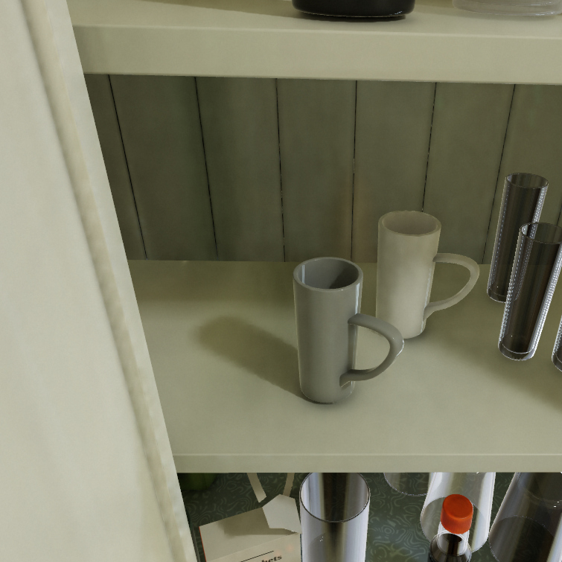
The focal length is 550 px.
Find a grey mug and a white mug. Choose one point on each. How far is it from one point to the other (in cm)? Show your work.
Grey mug: pixel (331, 298), depth ≈ 39.7 cm
White mug: pixel (406, 289), depth ≈ 50.2 cm
Gap in the image plane ≈ 6.5 cm
Depth gap = 50.2 − 39.7 = 10.5 cm
Distance = √(gap in the image plane² + depth gap²) = √(6.5² + 10.5²) = 12.3 cm
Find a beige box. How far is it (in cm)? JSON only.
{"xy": [265, 547], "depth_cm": 54.8}
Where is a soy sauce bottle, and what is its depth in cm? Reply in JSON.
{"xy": [457, 554], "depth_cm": 55.9}
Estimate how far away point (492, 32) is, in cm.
26.3
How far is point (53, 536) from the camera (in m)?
0.15
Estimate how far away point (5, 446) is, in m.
0.13
